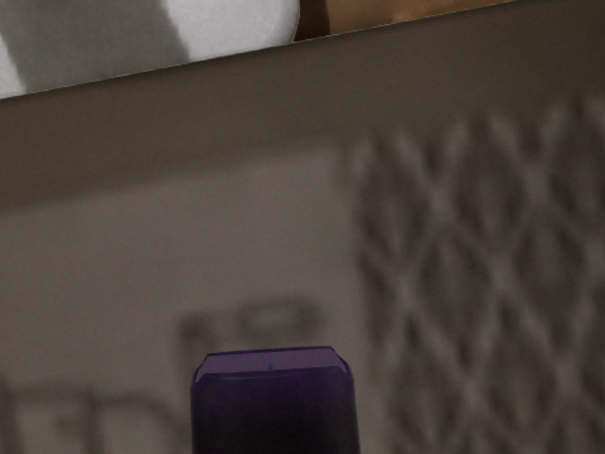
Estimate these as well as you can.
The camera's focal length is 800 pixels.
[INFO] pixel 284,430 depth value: 15.0 centimetres.
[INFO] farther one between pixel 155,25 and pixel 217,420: Pixel 155,25.
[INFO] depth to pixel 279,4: 73.6 centimetres.
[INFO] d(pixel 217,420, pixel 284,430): 1.3 centimetres.
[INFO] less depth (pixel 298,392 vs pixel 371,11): Pixel 298,392.
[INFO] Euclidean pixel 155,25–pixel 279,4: 11.5 centimetres.
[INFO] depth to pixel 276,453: 15.0 centimetres.
